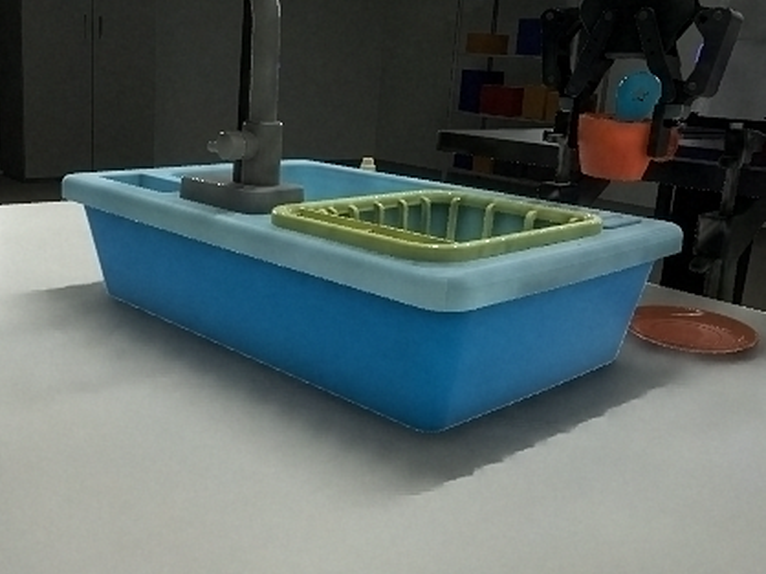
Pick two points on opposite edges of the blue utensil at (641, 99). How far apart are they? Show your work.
Physical span: about 2.7 cm
Opposite edges: (617, 92), (655, 103)
Span in pixels = sqrt((655 - 617)^2 + (103 - 92)^2) = 40 px
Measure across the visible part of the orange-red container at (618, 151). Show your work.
Physical span: about 4.3 cm
Opposite edges: (627, 121), (627, 179)
Span in pixels = 179 - 121 = 58 px
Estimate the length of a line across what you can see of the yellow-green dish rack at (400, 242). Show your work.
Physical span: about 19.8 cm
Opposite edges: (277, 226), (602, 226)
Span in pixels = 602 - 277 = 325 px
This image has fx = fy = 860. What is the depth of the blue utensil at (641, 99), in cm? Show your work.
Depth = focal length * physical span / span in pixels = 860 * 2.7 / 40 = 58.0 cm
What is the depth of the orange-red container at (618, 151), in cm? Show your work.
Depth = focal length * physical span / span in pixels = 860 * 4.3 / 58 = 63.8 cm
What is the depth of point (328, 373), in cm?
50.6
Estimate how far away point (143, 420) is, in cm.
46.3
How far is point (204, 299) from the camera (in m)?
0.581
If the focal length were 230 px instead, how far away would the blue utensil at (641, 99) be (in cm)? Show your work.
Depth = focal length * physical span / span in pixels = 230 * 2.7 / 40 = 15.5 cm
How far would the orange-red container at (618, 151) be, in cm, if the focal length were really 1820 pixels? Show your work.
Depth = focal length * physical span / span in pixels = 1820 * 4.3 / 58 = 134.9 cm
